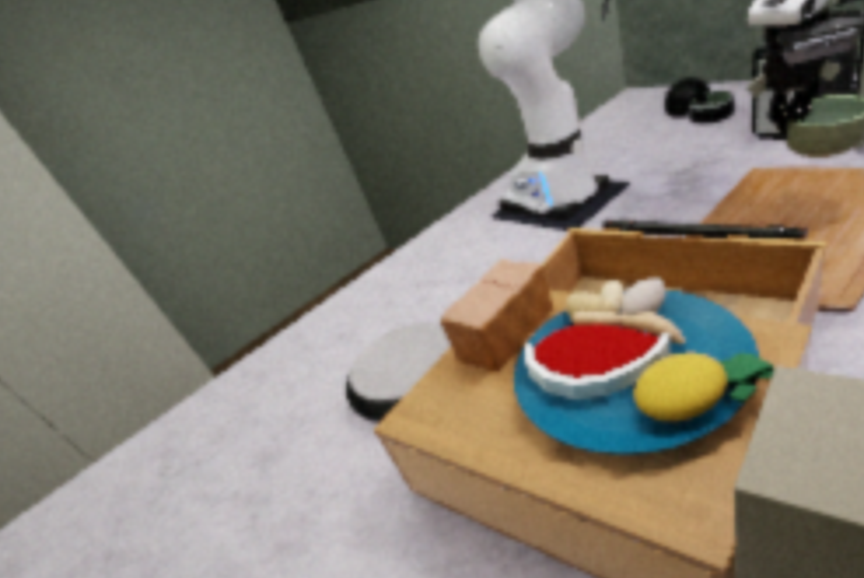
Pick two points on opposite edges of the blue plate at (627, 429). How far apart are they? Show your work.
True size: about 20.8 cm
Edges: (514, 394), (716, 427)
Size in the image = sqrt((716 - 514)^2 + (427 - 394)^2) = 205 px
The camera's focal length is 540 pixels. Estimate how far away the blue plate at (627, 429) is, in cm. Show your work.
Depth = focal length * true size / size in the image = 540 * 20.8 / 205 = 54.8 cm
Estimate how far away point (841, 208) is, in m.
0.92
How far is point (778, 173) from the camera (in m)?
1.06
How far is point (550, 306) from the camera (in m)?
0.72
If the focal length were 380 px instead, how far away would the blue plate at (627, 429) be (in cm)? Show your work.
Depth = focal length * true size / size in the image = 380 * 20.8 / 205 = 38.6 cm
